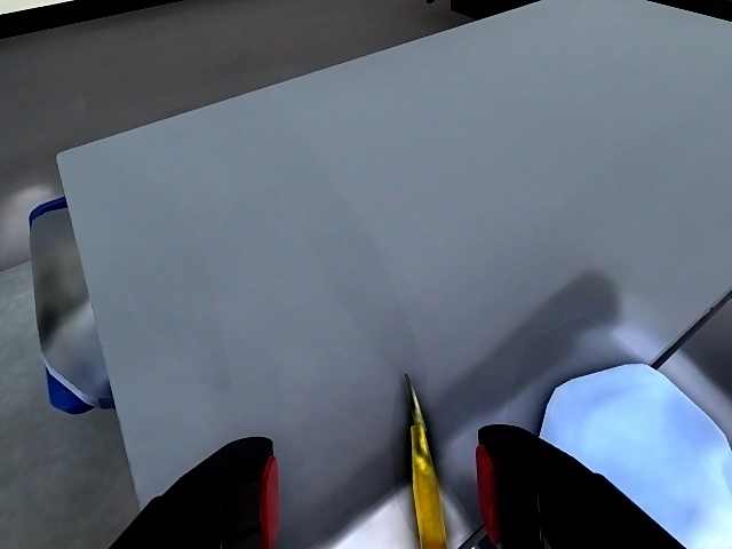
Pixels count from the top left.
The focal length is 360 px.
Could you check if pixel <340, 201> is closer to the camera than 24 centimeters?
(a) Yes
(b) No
b
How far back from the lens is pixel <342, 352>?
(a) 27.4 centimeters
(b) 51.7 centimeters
a
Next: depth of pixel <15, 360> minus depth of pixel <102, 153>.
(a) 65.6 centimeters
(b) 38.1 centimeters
a
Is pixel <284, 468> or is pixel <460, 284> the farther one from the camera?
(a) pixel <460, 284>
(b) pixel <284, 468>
a
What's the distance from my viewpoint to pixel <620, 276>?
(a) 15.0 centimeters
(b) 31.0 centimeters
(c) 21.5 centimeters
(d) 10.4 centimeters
b
